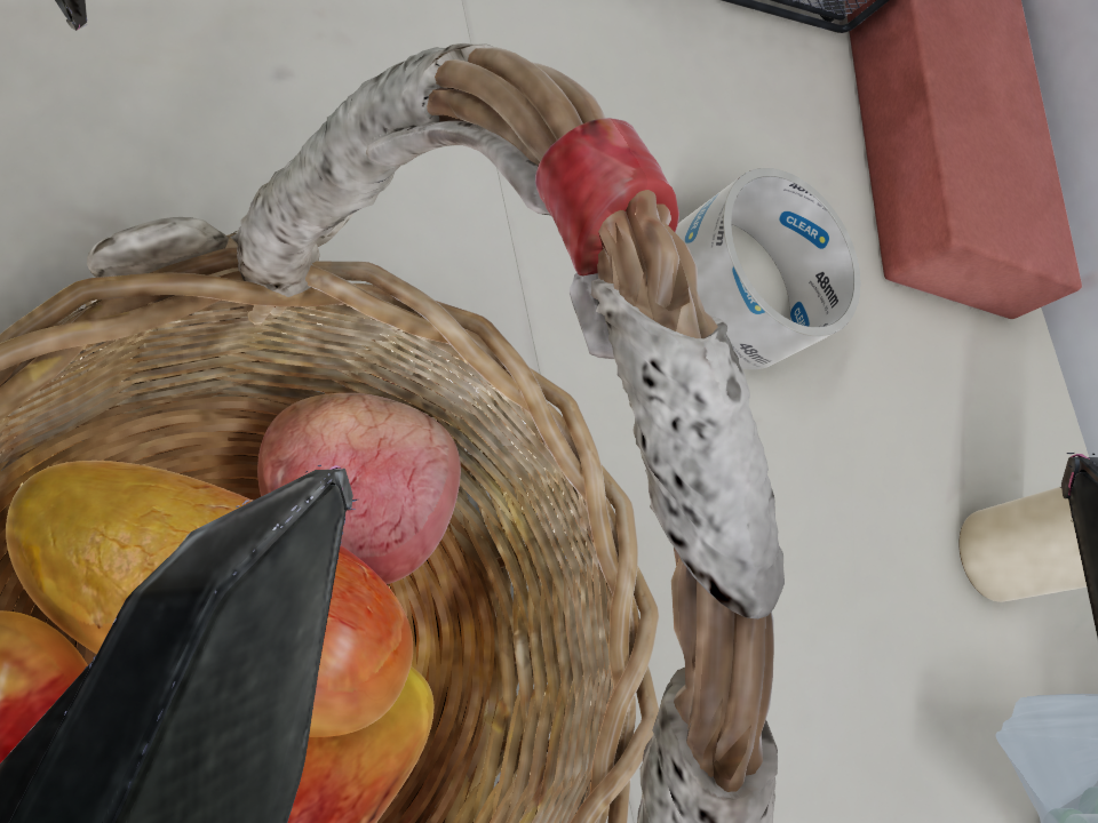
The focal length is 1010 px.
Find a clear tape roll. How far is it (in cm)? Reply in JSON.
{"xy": [811, 231], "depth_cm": 51.3}
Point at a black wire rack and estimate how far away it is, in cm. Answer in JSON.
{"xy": [845, 6], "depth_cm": 62.2}
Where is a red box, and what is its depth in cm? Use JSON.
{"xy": [976, 192], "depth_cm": 57.6}
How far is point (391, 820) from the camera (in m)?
0.326
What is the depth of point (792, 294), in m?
0.533
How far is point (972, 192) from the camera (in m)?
0.574
